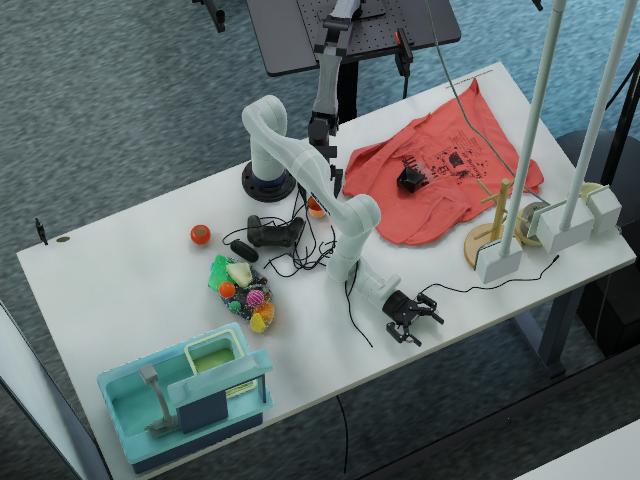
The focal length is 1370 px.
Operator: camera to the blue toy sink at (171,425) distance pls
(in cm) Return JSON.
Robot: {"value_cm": 342}
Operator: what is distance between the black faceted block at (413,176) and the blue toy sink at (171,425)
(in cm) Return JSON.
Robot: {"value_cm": 102}
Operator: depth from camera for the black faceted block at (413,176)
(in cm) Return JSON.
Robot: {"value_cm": 389}
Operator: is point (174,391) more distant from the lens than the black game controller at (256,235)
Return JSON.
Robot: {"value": false}
